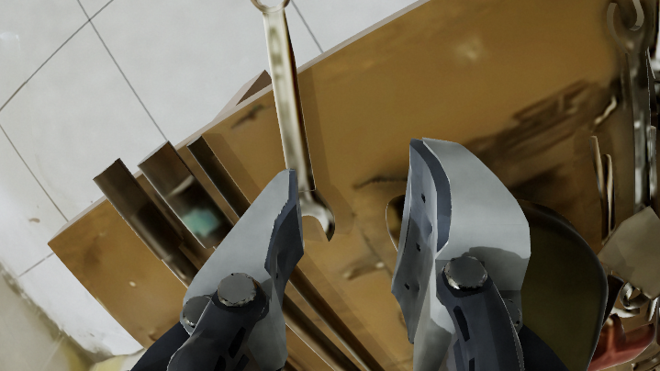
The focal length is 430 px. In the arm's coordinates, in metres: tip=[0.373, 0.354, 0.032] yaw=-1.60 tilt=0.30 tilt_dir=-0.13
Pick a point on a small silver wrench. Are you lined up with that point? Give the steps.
Small silver wrench: pixel (272, 21)
Going straight down, the gripper lands at: (345, 111)
Error right in the picture ≈ -0.030 m
Error up in the picture ≈ 0.041 m
Picture right, in the arm's axes = (cos(yaw), sin(yaw)) = (cos(-1.60), sin(-1.60)) = (-0.029, -1.000)
Picture up, in the arm's axes = (-sin(yaw), cos(yaw)) = (1.000, -0.029)
Move = error right × picture right + error up × picture up = -0.030 × (-0.029, -1.000) + 0.041 × (1.000, -0.029) = (0.042, 0.029) m
Goal = tip + move = (0.373, 0.354) + (0.042, 0.029) = (0.415, 0.383) m
Length of the move = √(0.042² + 0.029²) = 0.051 m
Lined up (within 0.02 m)? 0.051 ≥ 0.02, so no
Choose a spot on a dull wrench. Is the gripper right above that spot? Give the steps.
Dull wrench: pixel (638, 35)
Going straight down, the gripper lands at: (345, 111)
Error right in the picture ≈ 0.141 m
Error up in the picture ≈ 0.041 m
Picture right, in the arm's axes = (cos(yaw), sin(yaw)) = (cos(-1.60), sin(-1.60)) = (-0.029, -1.000)
Picture up, in the arm's axes = (-sin(yaw), cos(yaw)) = (1.000, -0.029)
Move = error right × picture right + error up × picture up = 0.141 × (-0.029, -1.000) + 0.041 × (1.000, -0.029) = (0.037, -0.142) m
Goal = tip + move = (0.373, 0.354) + (0.037, -0.142) = (0.410, 0.212) m
Length of the move = √(0.037² + (-0.142)²) = 0.147 m
Lined up (within 0.02 m)? 0.147 ≥ 0.02, so no
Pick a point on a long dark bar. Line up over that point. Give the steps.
Long dark bar: pixel (300, 284)
Going straight down, the gripper lands at: (345, 111)
Error right in the picture ≈ -0.025 m
Error up in the picture ≈ -0.090 m
Picture right, in the arm's axes = (cos(yaw), sin(yaw)) = (cos(-1.60), sin(-1.60)) = (-0.029, -1.000)
Picture up, in the arm's axes = (-sin(yaw), cos(yaw)) = (1.000, -0.029)
Move = error right × picture right + error up × picture up = -0.025 × (-0.029, -1.000) + (-0.090) × (1.000, -0.029) = (-0.089, 0.028) m
Goal = tip + move = (0.373, 0.354) + (-0.089, 0.028) = (0.284, 0.382) m
Length of the move = √((-0.089)² + 0.028²) = 0.093 m
Lined up to begin with (within 0.02 m)? 0.093 ≥ 0.02, so no
